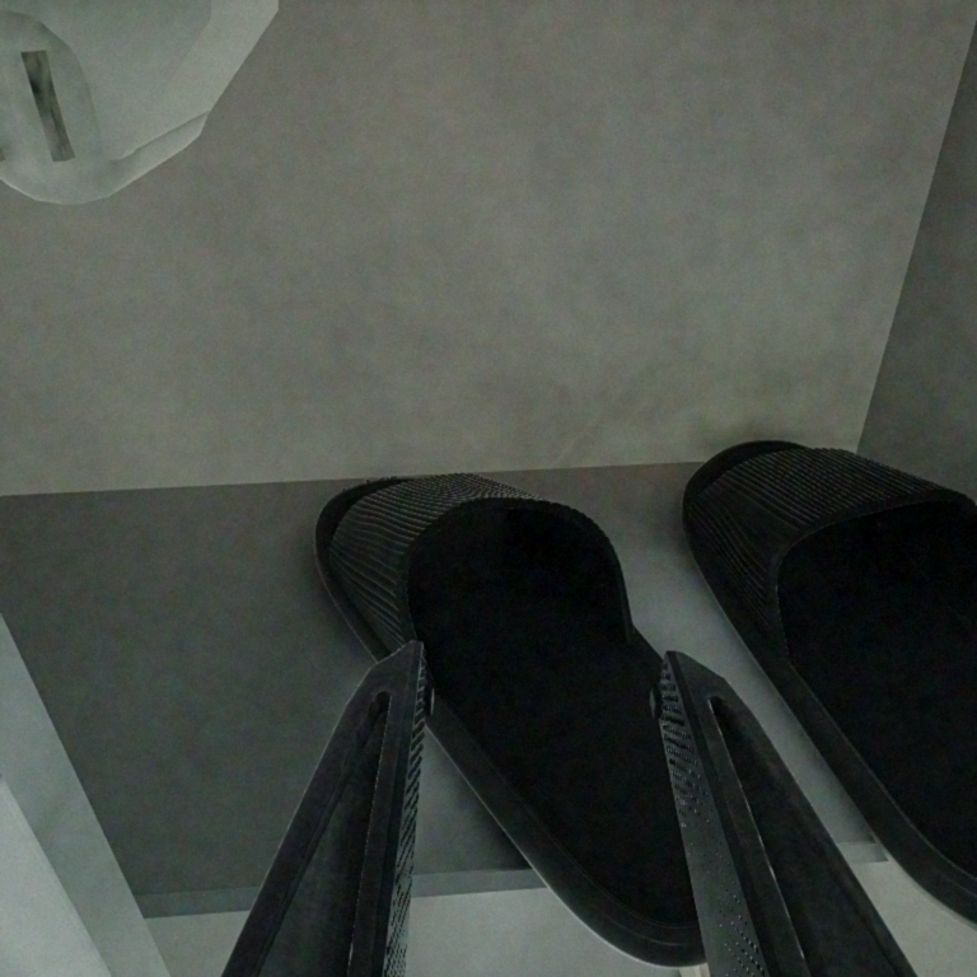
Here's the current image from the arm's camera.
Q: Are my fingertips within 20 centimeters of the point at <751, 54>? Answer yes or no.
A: no
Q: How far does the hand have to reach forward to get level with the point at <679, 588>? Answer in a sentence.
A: The point at <679, 588> is 19.8 centimeters ahead.
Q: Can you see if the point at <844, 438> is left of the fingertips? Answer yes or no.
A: no
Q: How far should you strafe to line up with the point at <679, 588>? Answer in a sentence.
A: It's 7.9 centimeters to the right.
